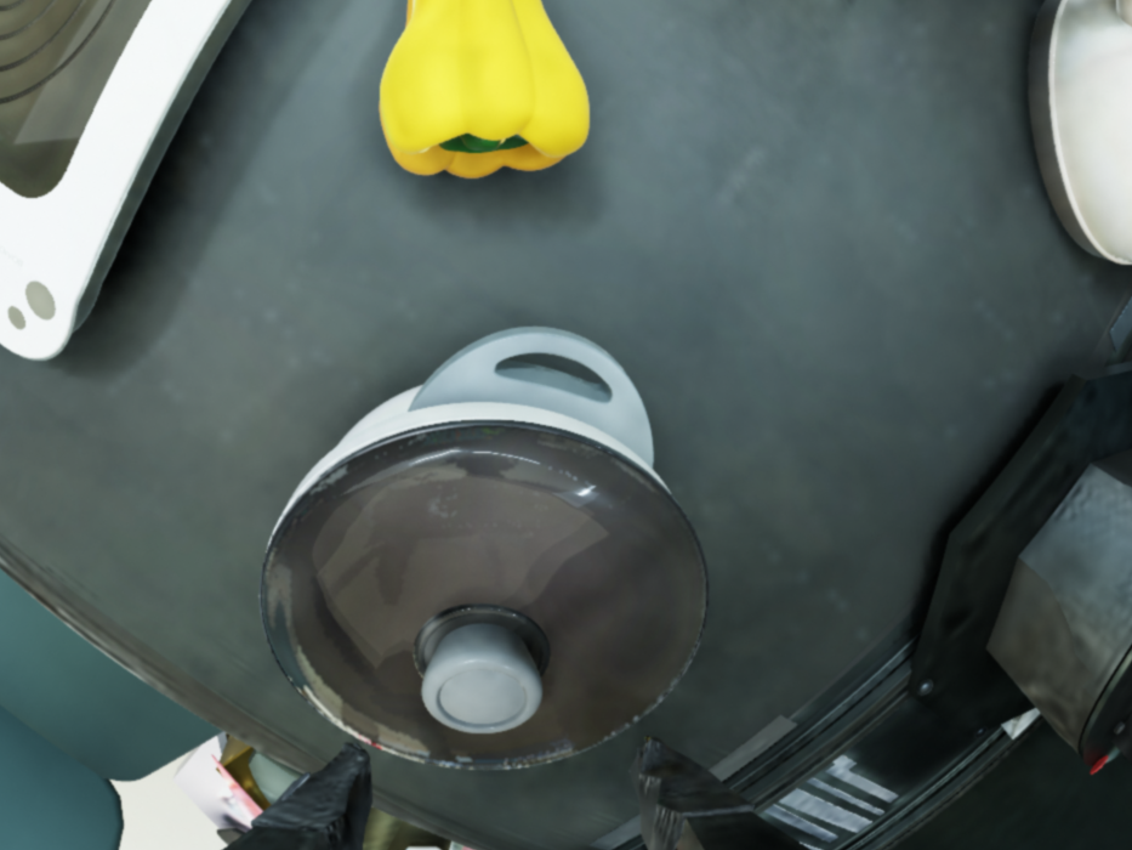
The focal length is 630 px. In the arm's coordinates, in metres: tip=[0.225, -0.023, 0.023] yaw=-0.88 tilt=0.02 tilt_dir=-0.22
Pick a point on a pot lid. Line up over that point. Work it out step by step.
Pot lid: at (498, 525)
Going straight down, the gripper lands at: (500, 700)
Offset right in the picture ≈ 0.000 m
Offset up in the picture ≈ 0.036 m
Picture right, in the arm's axes = (cos(yaw), sin(yaw)) = (cos(-0.88), sin(-0.88)) = (0.637, -0.771)
Picture up, in the arm's axes = (-sin(yaw), cos(yaw)) = (0.771, 0.637)
Move = offset right × picture right + offset up × picture up = 0.000 × (0.637, -0.771) + 0.036 × (0.771, 0.637) = (0.028, 0.023) m
Target = tip + move = (0.225, -0.023) + (0.028, 0.023) = (0.253, 0.000) m
Length of the move = √(0.028² + 0.023²) = 0.036 m
Lined up before the move (within 0.02 m)? 0.036 ≥ 0.02, so no
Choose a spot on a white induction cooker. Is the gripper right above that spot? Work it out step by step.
White induction cooker: at (58, 39)
Going straight down, the gripper lands at: (500, 700)
Offset right in the picture ≈ -0.118 m
Offset up in the picture ≈ 0.155 m
Picture right, in the arm's axes = (cos(yaw), sin(yaw)) = (cos(-0.88), sin(-0.88)) = (0.637, -0.771)
Picture up, in the arm's axes = (-sin(yaw), cos(yaw)) = (0.771, 0.637)
Move = offset right × picture right + offset up × picture up = -0.118 × (0.637, -0.771) + 0.155 × (0.771, 0.637) = (0.044, 0.190) m
Target = tip + move = (0.225, -0.023) + (0.044, 0.190) = (0.269, 0.167) m
Length of the move = √(0.044² + 0.190²) = 0.195 m
Lined up (within 0.02 m)? 0.195 ≥ 0.02, so no
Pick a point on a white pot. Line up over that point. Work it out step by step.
White pot: at (619, 407)
Going straight down, the gripper lands at: (500, 700)
Offset right in the picture ≈ 0.029 m
Offset up in the picture ≈ 0.055 m
Picture right, in the arm's axes = (cos(yaw), sin(yaw)) = (cos(-0.88), sin(-0.88)) = (0.637, -0.771)
Picture up, in the arm's axes = (-sin(yaw), cos(yaw)) = (0.771, 0.637)
Move = offset right × picture right + offset up × picture up = 0.029 × (0.637, -0.771) + 0.055 × (0.771, 0.637) = (0.061, 0.013) m
Target = tip + move = (0.225, -0.023) + (0.061, 0.013) = (0.286, -0.010) m
Length of the move = √(0.061² + 0.013²) = 0.062 m
Lined up before the move (within 0.02 m)? 0.062 ≥ 0.02, so no
